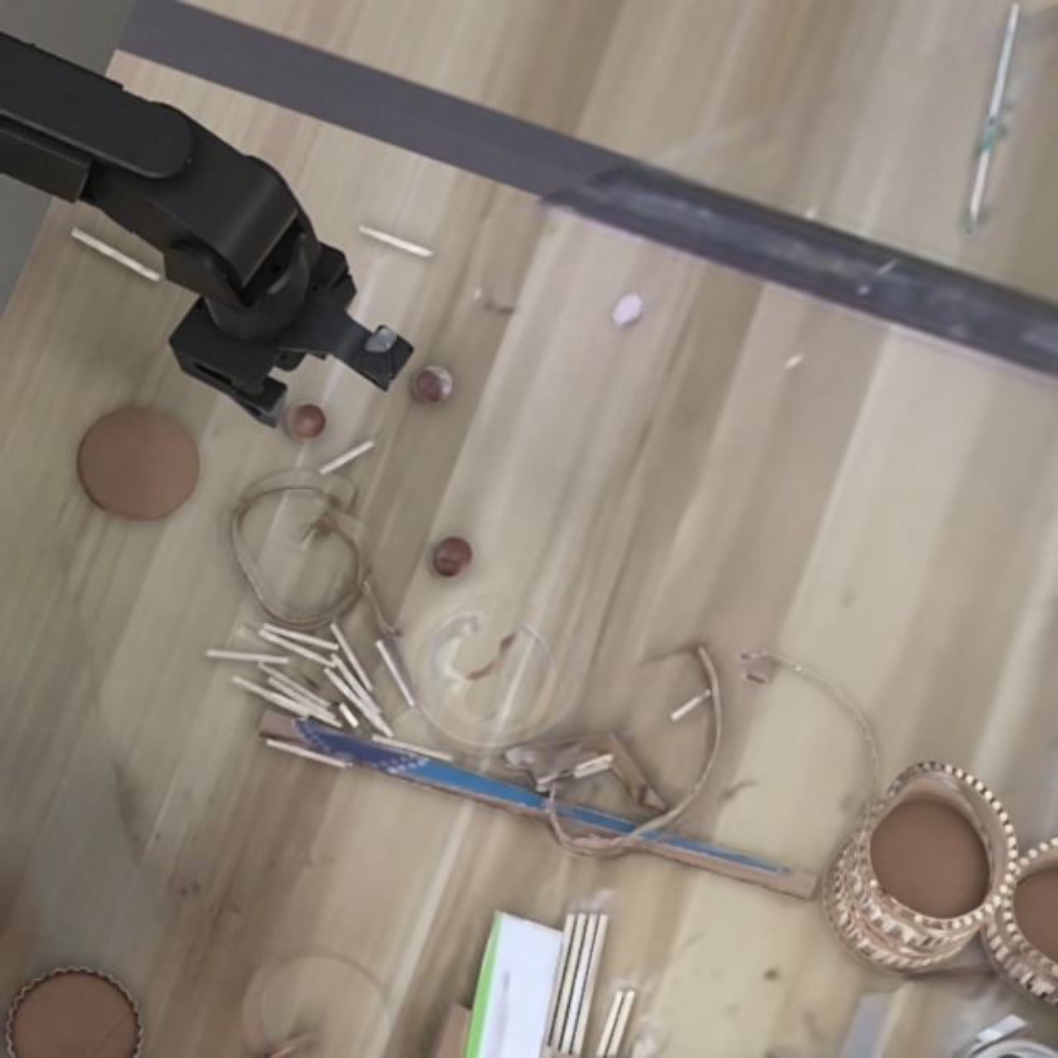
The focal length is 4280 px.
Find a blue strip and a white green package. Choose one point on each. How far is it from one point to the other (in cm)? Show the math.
Blue strip: pixel (273, 729), depth: about 257.3 cm
White green package: pixel (514, 1025), depth: about 250.4 cm
Offset in the image plane: about 22.3 cm
Depth offset = 257.3 - 250.4 = 6.9 cm
Total distance = sqrt(offset in the image plane^2 + depth offset^2) = sqrt(22.3^2 + 6.9^2) = 23.3 cm
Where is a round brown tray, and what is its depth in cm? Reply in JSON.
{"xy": [65, 1024], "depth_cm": 249.4}
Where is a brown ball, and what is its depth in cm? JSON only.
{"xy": [308, 420], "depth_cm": 263.0}
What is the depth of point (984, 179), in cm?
275.8
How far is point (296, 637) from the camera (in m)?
2.593
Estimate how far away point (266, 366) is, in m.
2.497
